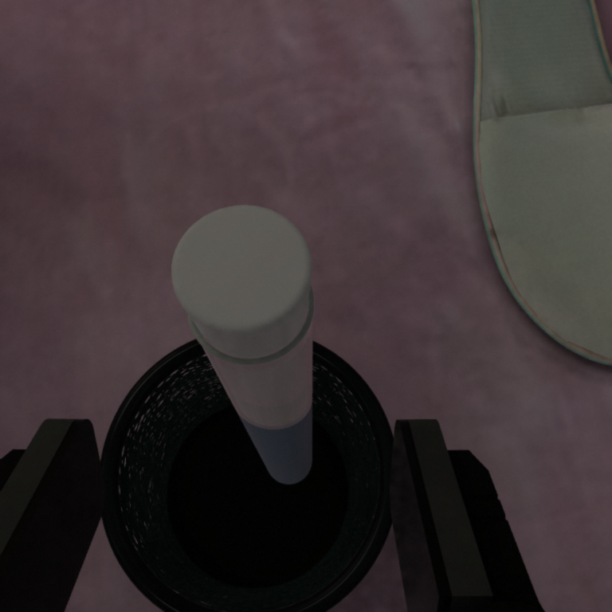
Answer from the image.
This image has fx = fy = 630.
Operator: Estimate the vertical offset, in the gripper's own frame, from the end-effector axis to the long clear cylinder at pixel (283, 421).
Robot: down: 12 millimetres
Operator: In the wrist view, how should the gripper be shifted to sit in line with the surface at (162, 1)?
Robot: left: 74 millimetres, up: 62 millimetres
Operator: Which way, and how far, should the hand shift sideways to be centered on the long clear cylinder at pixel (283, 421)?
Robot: right: 6 millimetres
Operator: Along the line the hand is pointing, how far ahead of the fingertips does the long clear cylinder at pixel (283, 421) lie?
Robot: 28 millimetres
